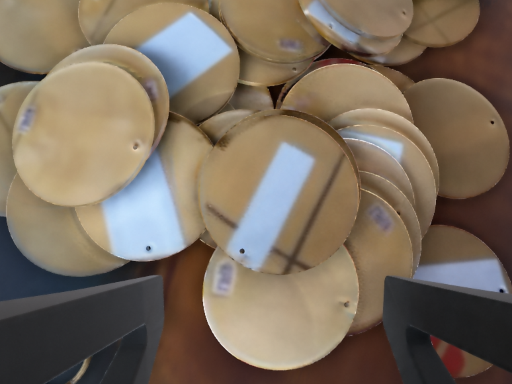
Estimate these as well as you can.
Input: Is the breadth of the wooden tag at (86, 121) smaller than 30 millimeters?
Output: nope
